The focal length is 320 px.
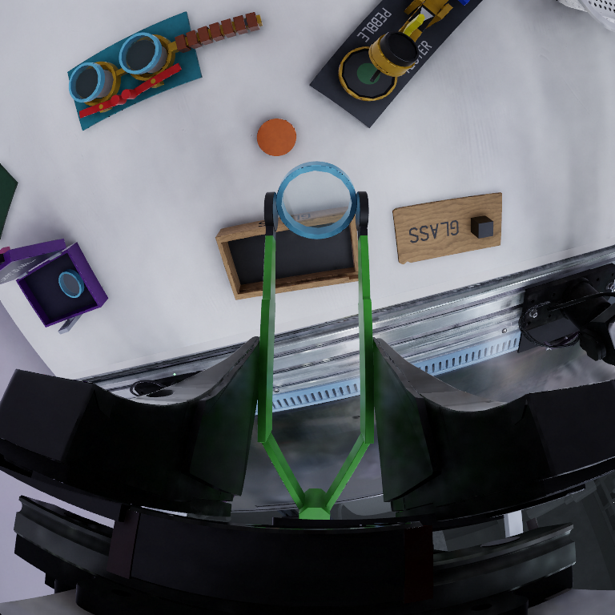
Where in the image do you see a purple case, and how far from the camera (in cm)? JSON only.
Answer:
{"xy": [30, 272], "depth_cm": 31.2}

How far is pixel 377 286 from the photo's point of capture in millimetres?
366

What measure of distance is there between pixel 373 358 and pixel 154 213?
289mm

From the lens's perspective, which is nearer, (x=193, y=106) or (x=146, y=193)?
(x=193, y=106)

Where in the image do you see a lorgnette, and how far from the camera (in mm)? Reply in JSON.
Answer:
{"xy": [196, 40], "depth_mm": 195}

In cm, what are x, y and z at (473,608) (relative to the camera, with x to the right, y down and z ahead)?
(1.8, 3.3, 2.0)

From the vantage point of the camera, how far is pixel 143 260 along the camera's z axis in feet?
1.11

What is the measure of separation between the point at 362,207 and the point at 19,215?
0.45m

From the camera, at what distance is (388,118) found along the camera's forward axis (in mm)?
259

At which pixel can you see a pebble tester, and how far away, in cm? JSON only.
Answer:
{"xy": [359, 66], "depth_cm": 20.8}

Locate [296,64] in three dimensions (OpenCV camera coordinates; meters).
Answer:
(-0.010, -0.222, 0.230)

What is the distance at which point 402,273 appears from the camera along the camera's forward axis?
0.36 m

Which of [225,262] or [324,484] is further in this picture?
[324,484]

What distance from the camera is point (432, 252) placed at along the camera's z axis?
0.34 metres

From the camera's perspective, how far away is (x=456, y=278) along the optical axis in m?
0.36

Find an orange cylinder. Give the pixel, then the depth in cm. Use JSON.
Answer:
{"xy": [275, 139], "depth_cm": 25.8}

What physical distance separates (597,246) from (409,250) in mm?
327

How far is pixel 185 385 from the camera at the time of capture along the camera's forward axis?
82mm

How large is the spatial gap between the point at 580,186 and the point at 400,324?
321mm

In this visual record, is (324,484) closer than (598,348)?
No

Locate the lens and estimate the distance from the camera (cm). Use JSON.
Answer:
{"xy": [316, 189], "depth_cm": 14.5}

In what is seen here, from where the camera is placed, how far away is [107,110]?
0.754 feet

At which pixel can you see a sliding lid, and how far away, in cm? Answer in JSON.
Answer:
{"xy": [464, 233], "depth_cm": 32.3}
